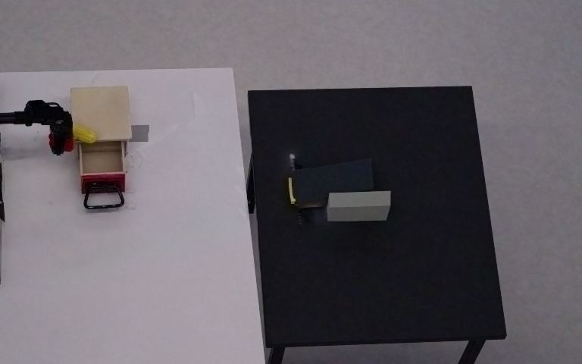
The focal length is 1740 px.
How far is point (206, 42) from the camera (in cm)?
553.2
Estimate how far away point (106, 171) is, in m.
4.480
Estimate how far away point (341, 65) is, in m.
5.540
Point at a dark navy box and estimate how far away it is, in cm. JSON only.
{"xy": [345, 177], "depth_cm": 455.2}
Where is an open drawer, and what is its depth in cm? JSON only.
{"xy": [98, 171], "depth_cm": 447.7}
